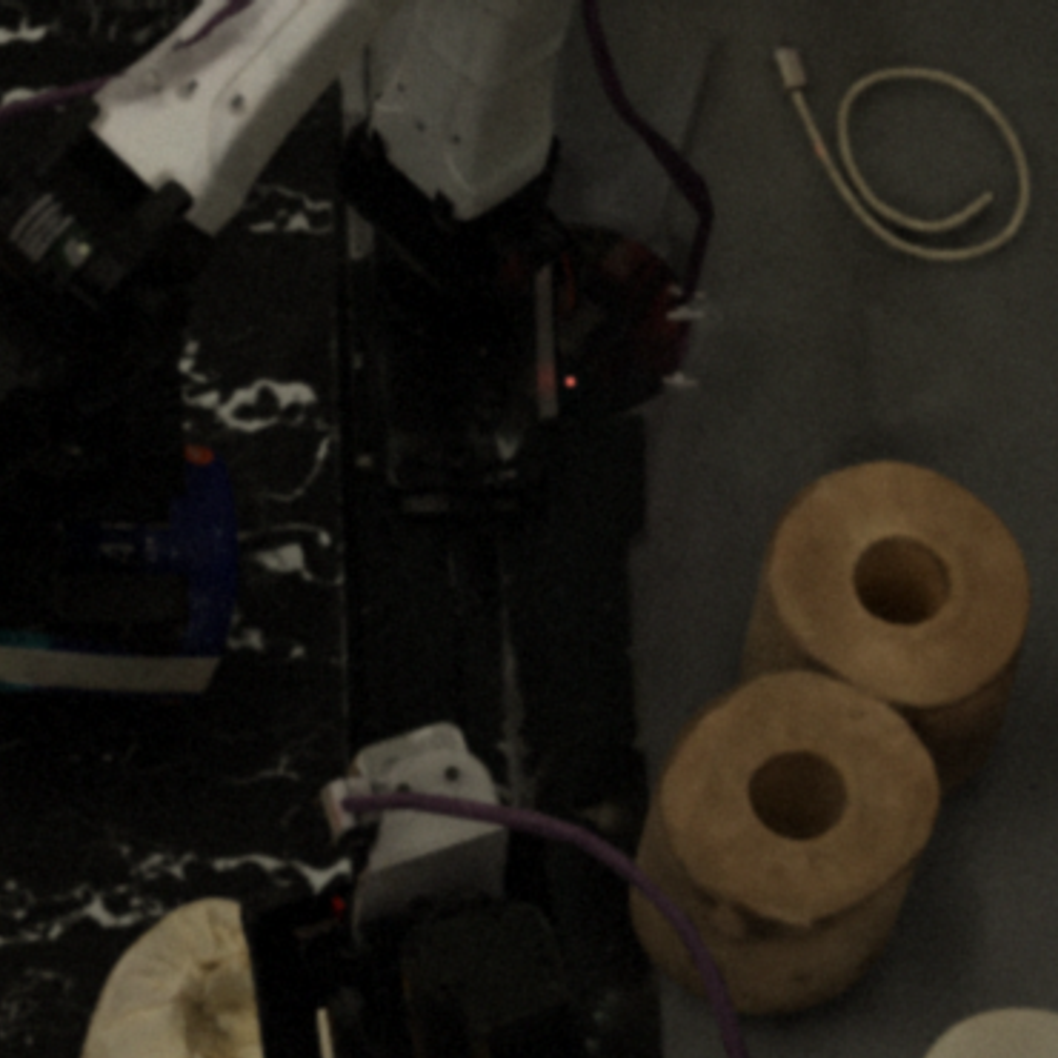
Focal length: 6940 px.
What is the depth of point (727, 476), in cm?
305.0
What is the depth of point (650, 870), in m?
2.904
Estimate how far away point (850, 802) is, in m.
2.871
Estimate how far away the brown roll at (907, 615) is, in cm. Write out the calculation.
Actual size ≈ 11.8 cm
Opposite edges: (769, 537), (1015, 677)
Size in pixels = √((1015 − 769)² + (677 − 537)²) = 283 px
Depth = focal length × actual size / size in pixels = 6940 × 11.8 / 283 = 289.4 cm
